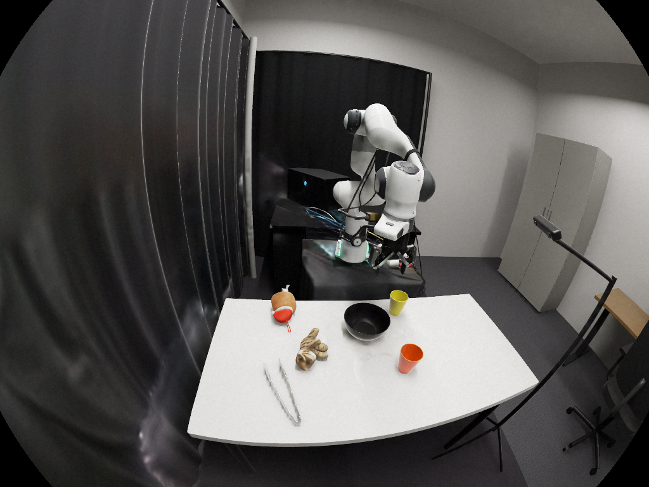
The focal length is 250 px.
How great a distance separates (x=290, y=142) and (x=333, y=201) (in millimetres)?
736

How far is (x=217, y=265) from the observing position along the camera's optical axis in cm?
150.7

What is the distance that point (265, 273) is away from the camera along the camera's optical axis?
98.33 inches

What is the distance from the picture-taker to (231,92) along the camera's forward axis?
1407 mm

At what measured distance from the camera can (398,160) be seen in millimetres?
2420

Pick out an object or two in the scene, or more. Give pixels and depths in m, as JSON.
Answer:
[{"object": "yellow cup", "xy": [395, 305], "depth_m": 0.954}, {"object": "orange cup", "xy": [409, 354], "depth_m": 0.750}, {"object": "black bowl", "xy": [370, 319], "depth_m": 0.945}]

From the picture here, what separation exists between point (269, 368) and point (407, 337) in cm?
51.9

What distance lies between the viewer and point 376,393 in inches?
25.84

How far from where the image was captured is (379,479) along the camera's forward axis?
85.8 cm

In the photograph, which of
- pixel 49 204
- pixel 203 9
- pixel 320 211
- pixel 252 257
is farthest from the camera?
pixel 252 257

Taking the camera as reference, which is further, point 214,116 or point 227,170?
point 227,170

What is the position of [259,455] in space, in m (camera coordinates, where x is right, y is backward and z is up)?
(-0.336, -0.946, -1.097)

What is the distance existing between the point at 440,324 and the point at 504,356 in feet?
1.041

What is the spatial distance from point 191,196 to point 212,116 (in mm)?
489

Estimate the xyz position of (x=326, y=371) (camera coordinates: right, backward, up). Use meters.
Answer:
(0.005, -0.727, -0.404)

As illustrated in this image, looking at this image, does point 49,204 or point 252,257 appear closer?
point 49,204

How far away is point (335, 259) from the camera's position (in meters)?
1.283

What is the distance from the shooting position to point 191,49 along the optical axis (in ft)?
2.440
